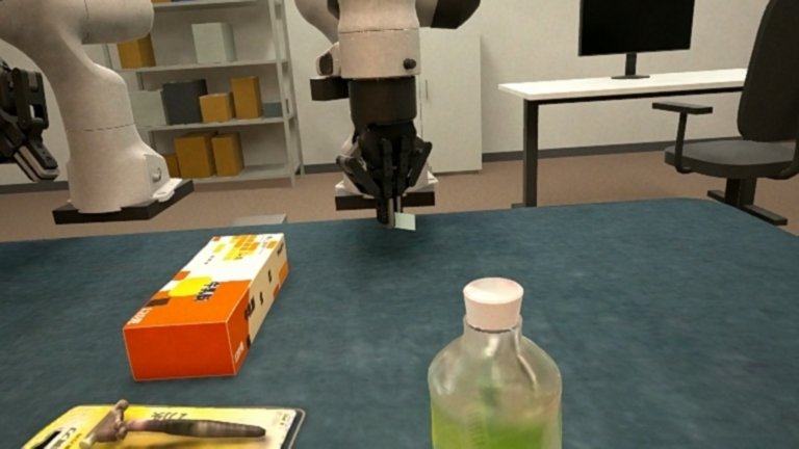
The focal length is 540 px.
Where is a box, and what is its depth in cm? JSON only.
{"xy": [216, 290], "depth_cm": 51.4}
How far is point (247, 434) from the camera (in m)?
0.376
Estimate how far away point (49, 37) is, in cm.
84.3
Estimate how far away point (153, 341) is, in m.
0.457
